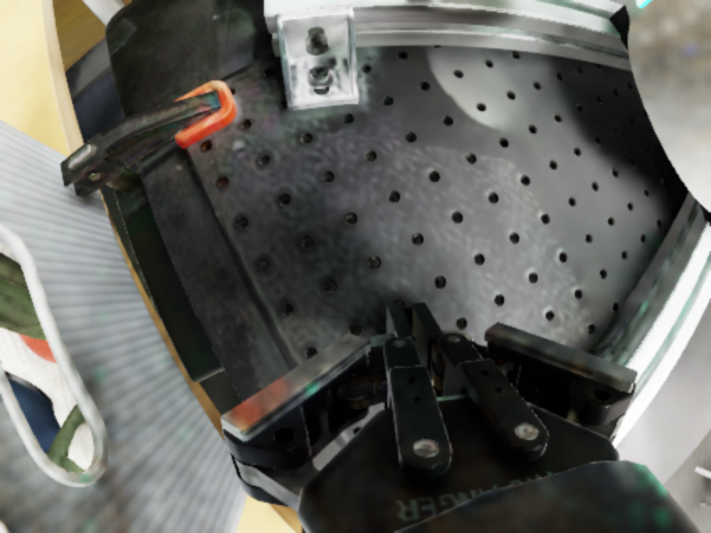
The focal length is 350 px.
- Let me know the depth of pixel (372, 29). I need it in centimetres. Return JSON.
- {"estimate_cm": 16.7}
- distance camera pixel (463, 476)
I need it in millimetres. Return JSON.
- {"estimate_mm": 67}
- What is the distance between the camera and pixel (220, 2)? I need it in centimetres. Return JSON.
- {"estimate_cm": 19.3}
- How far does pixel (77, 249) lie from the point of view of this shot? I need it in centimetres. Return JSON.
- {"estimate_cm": 14.7}
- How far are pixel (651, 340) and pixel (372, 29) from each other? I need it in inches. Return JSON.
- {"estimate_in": 9.3}
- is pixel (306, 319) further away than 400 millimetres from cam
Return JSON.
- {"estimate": false}
